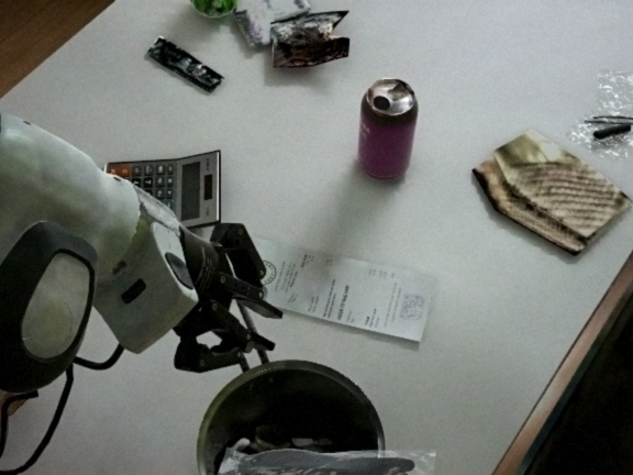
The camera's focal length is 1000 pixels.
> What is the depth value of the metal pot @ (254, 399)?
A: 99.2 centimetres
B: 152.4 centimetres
A: 99.2 centimetres
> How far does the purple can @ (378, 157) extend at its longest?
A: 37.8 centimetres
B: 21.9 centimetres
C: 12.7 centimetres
C: 12.7 centimetres
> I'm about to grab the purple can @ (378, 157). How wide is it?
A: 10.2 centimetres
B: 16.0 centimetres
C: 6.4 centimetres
C: 6.4 centimetres
